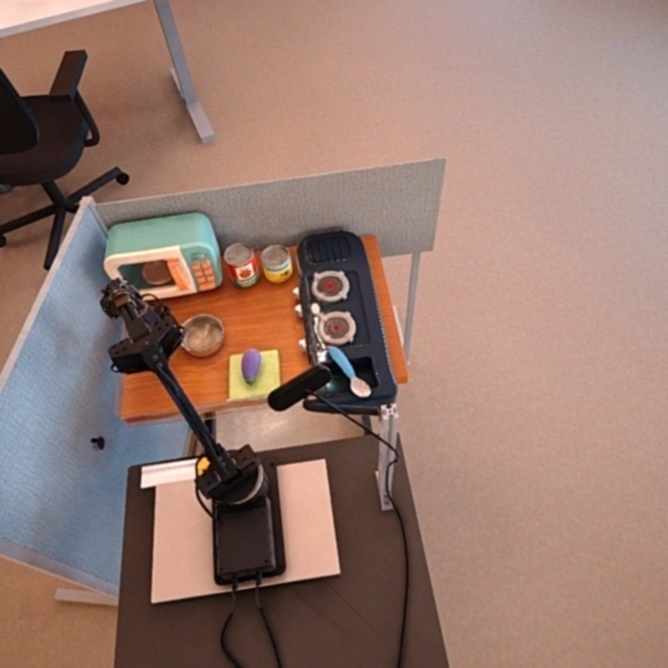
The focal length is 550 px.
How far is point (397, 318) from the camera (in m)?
2.06
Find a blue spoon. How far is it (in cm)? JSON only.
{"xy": [363, 389], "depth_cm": 107.1}
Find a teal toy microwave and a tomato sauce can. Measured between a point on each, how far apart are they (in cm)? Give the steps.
Teal toy microwave: at (162, 246), depth ≈ 116.2 cm
Tomato sauce can: at (248, 279), depth ≈ 126.3 cm
Difference across the image ≈ 17.6 cm
Depth difference = 126.3 − 116.2 = 10.1 cm
Straight-line distance = √(difference across the image² + depth difference²) = √(17.6² + 10.1²) = 20.3 cm
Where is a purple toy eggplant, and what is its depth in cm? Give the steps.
Location: (250, 374)
Edges: (245, 381), (254, 349)
Size in the image = √((254 − 245)² + (381 − 349)²) = 33 px
True size ≈ 6.8 cm
Depth = focal length × true size / size in the image = 550 × 6.8 / 33 = 113.3 cm
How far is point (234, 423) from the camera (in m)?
1.88
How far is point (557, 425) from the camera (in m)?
1.82
